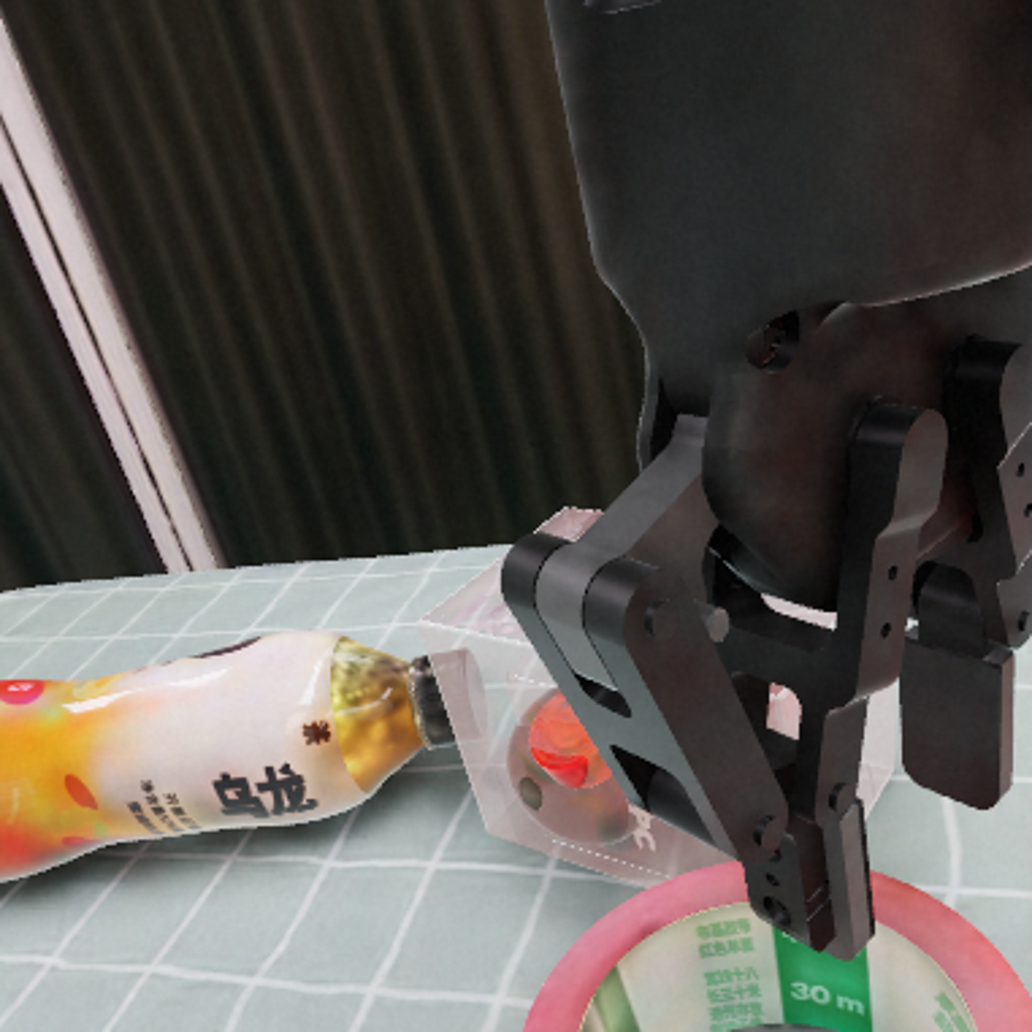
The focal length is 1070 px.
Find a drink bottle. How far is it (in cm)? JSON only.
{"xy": [209, 743], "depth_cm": 33.7}
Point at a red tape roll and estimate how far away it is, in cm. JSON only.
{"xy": [646, 992], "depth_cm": 24.6}
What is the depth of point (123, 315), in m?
0.80
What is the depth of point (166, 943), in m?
0.33
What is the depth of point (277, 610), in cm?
51.5
